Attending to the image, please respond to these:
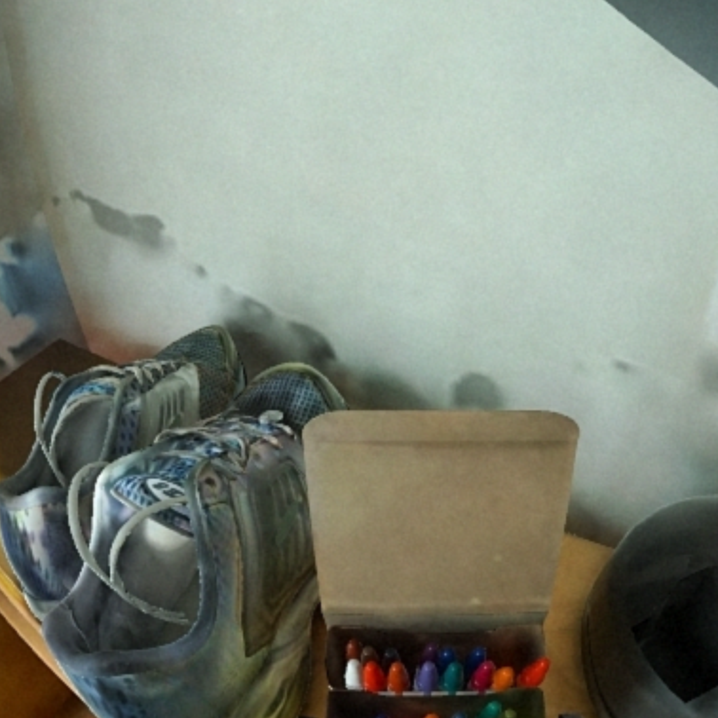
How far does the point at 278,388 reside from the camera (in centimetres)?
35.2

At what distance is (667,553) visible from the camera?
208 mm

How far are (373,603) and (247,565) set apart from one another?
0.278ft

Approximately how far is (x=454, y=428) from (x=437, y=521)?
0.031 m

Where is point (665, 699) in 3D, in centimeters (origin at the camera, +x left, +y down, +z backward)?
(-13.1, 14.4, -16.8)

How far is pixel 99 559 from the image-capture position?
21.1cm

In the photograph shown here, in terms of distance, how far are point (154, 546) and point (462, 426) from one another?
0.649 feet

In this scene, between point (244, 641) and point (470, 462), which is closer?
point (470, 462)

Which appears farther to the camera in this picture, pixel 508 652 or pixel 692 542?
pixel 692 542

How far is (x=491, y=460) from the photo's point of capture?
136 millimetres

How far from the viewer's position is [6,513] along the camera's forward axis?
0.227m

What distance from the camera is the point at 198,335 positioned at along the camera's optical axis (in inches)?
16.82

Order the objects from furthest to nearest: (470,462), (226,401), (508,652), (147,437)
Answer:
1. (226,401)
2. (147,437)
3. (508,652)
4. (470,462)

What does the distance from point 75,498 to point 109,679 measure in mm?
72

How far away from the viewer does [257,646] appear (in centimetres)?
20.8

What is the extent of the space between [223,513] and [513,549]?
13.1cm

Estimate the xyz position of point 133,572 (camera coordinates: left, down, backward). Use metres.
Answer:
(0.114, 0.102, -0.234)

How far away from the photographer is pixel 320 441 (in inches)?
5.48

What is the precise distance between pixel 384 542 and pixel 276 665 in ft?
0.407

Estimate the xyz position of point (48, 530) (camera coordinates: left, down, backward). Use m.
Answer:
(0.161, 0.081, -0.231)

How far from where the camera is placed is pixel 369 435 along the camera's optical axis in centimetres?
13.6

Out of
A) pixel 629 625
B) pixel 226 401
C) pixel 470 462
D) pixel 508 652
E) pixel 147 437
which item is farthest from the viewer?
pixel 226 401

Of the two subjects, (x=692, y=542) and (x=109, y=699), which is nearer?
(x=109, y=699)
